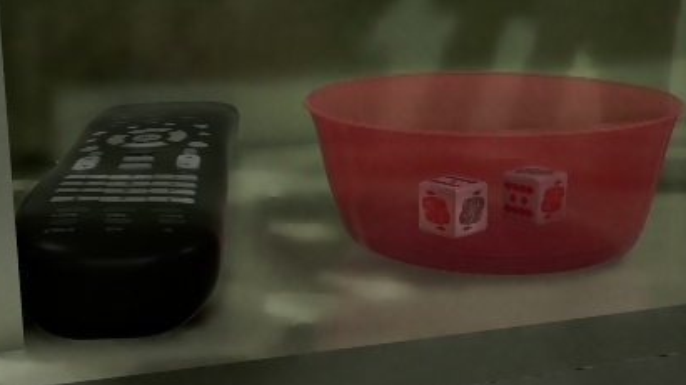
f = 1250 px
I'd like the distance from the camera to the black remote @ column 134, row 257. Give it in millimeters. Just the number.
310

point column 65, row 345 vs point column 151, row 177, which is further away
point column 151, row 177

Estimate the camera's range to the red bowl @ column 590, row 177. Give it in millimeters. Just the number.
346

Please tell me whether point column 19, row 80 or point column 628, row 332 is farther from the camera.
point column 19, row 80

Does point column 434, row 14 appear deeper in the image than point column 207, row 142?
Yes.

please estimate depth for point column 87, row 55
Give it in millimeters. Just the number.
522

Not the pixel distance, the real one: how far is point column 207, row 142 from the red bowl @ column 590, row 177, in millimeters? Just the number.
129

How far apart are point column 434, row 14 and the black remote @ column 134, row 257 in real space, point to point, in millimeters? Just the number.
292

